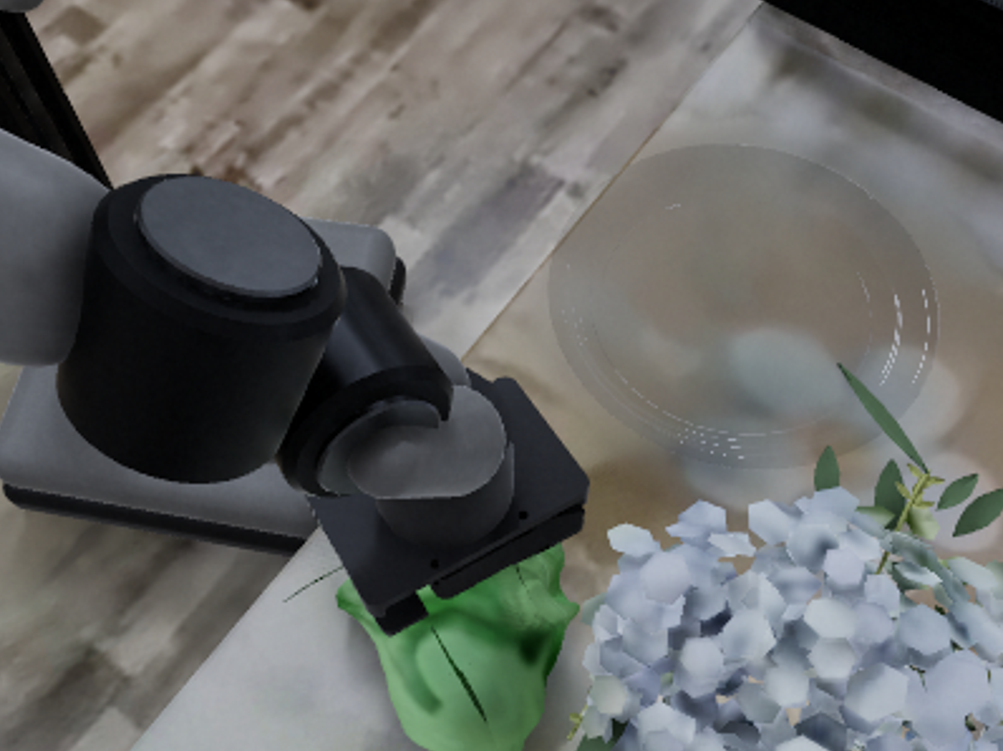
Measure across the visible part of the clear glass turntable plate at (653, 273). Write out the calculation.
True size ≈ 24.3 cm
Edge pixels: (550, 306), (937, 306)
Size in pixels = 937 − 550 = 387 px
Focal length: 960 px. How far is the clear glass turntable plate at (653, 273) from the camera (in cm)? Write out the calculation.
Distance from the camera = focal length × true size / size in pixels = 960 × 24.3 / 387 = 60.3 cm
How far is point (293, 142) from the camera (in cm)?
169.4
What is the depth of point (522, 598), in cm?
49.8
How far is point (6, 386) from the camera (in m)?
1.523
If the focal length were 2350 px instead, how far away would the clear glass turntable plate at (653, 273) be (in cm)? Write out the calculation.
Distance from the camera = focal length × true size / size in pixels = 2350 × 24.3 / 387 = 147.6 cm
